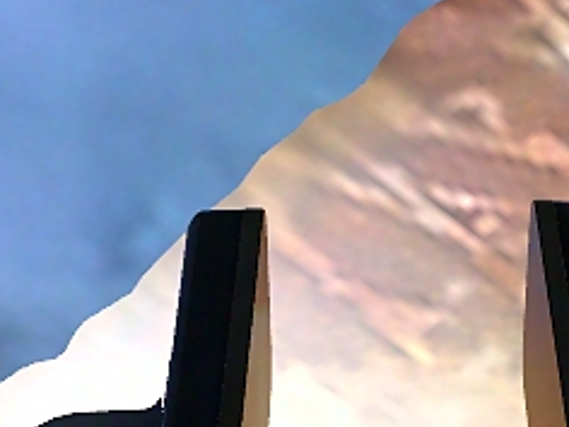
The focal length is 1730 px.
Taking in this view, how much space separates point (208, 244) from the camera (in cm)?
15.7

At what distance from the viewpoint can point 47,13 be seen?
1.255ft

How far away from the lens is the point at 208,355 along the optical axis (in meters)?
0.143

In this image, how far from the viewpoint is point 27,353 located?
0.438 metres

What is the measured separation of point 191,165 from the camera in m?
0.413

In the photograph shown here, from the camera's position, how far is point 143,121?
0.403 metres

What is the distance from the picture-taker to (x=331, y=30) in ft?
1.305

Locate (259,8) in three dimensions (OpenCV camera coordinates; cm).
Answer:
(-0.6, -4.6, 39.1)

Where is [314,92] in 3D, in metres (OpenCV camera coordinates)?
(0.007, -0.028, 0.408)

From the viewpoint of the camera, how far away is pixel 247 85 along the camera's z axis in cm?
40.2

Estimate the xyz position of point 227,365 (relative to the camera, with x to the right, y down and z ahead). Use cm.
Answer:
(-0.5, 1.2, 14.1)

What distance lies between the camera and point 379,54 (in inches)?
15.94
